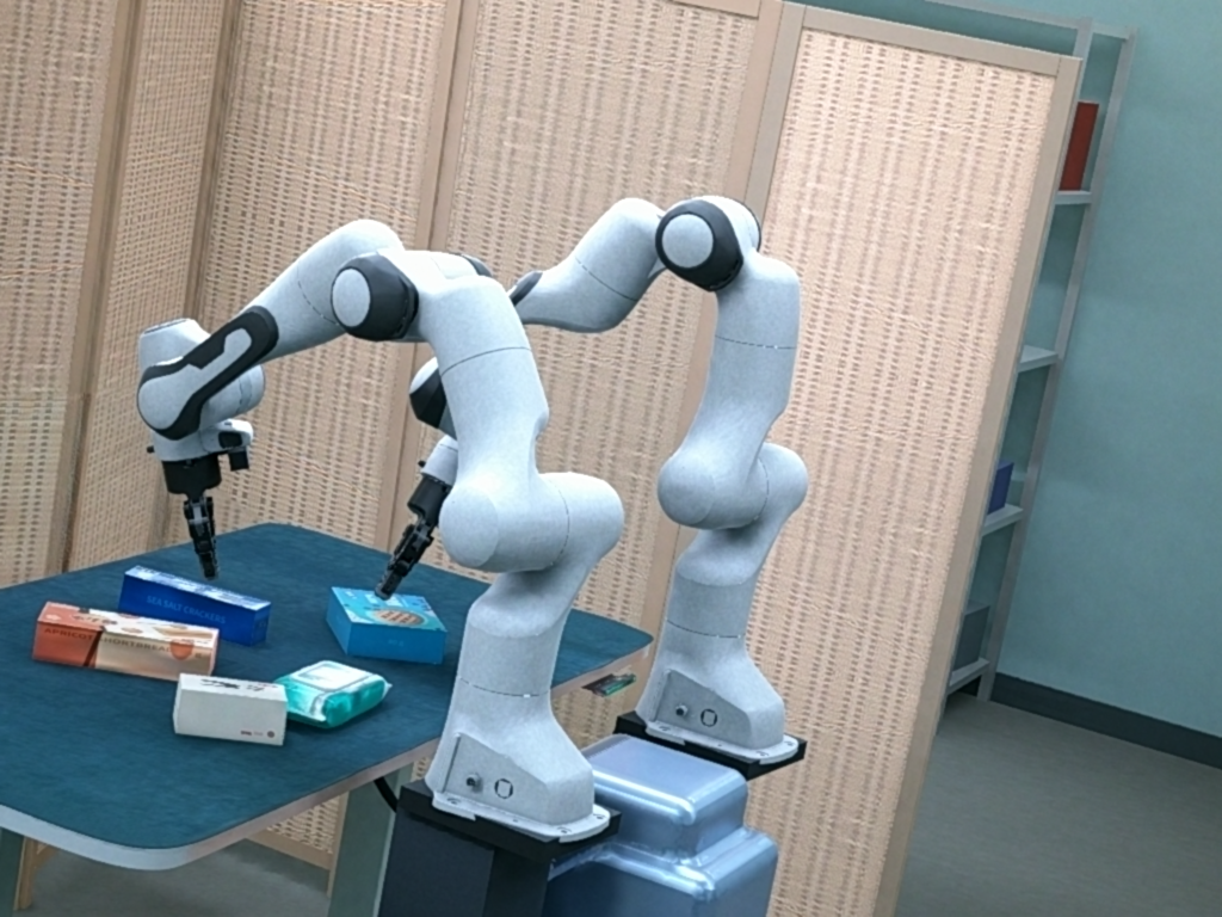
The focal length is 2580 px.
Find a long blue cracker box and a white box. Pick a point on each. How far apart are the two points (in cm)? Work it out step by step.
Long blue cracker box: at (248, 627), depth ≈ 350.3 cm
White box: at (222, 706), depth ≈ 310.5 cm
Gap in the image plane ≈ 7.3 cm
Depth gap = 350.3 − 310.5 = 39.8 cm
Total distance = √(gap in the image plane² + depth gap²) = √(7.3² + 39.8²) = 40.5 cm
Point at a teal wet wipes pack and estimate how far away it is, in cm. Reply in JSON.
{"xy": [318, 705], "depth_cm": 320.7}
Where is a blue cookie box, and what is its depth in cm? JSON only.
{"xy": [376, 629], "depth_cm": 355.7}
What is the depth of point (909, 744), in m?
4.191
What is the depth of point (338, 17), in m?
4.483
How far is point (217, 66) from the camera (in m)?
4.574
